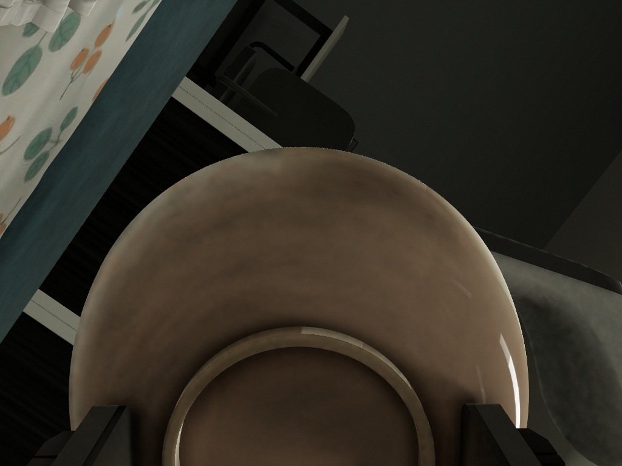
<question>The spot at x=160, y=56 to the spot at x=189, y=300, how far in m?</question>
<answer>roughly 0.628 m</answer>
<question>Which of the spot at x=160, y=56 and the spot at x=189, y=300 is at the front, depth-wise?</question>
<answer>the spot at x=189, y=300</answer>
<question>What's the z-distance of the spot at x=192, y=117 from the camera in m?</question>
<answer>roughly 1.637 m</answer>
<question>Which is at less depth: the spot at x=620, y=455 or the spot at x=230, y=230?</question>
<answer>the spot at x=230, y=230</answer>
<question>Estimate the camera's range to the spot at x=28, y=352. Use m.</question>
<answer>roughly 1.446 m</answer>
